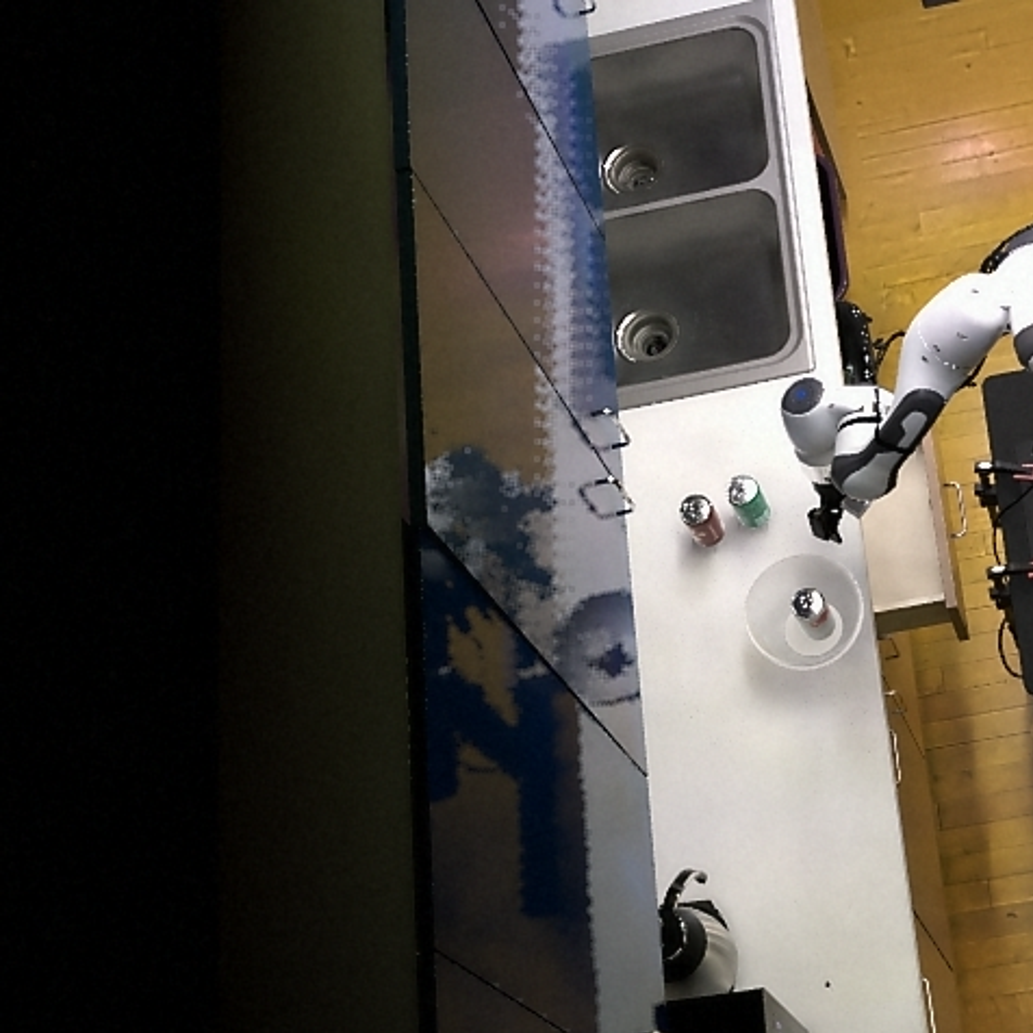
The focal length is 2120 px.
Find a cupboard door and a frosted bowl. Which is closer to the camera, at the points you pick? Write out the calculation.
Cupboard door: pixel (506, 875), depth ≈ 220.3 cm
Frosted bowl: pixel (836, 580), depth ≈ 353.0 cm
Comparison: 220.3 < 353.0
Answer: cupboard door
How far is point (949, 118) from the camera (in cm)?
492.1
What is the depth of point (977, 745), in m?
4.331
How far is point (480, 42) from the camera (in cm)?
269.1
